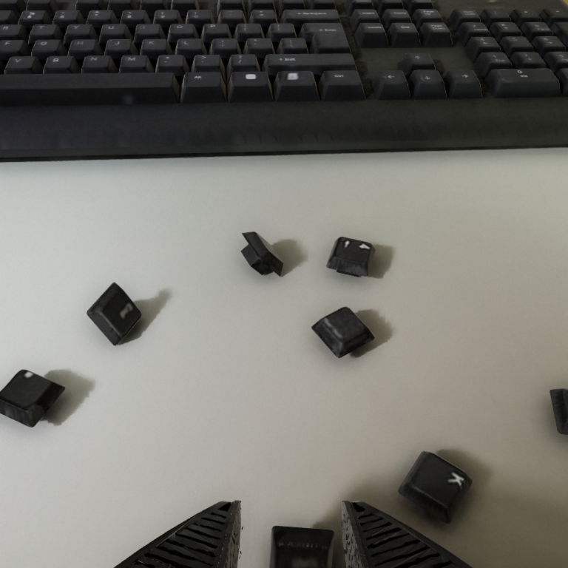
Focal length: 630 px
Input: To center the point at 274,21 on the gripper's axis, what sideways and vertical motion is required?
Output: left: 0.3 inches and up: 5.7 inches
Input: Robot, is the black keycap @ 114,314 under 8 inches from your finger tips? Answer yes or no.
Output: yes
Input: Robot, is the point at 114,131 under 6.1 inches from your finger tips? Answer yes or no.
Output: no
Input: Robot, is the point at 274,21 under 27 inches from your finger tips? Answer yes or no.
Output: yes
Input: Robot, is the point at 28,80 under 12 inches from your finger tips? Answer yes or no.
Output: yes
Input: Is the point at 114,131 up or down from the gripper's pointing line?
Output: up
